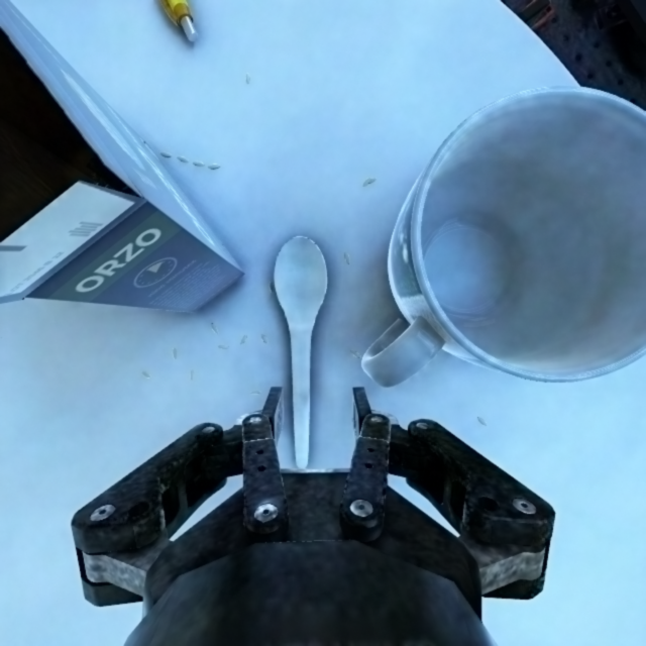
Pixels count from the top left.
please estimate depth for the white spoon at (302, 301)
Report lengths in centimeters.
21.6 cm
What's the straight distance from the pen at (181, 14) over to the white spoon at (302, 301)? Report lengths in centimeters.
19.6 cm
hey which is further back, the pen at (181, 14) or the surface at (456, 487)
the pen at (181, 14)
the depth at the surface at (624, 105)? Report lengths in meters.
0.129 m
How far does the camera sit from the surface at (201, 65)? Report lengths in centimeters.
21.7 cm
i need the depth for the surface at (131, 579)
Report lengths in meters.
0.087 m
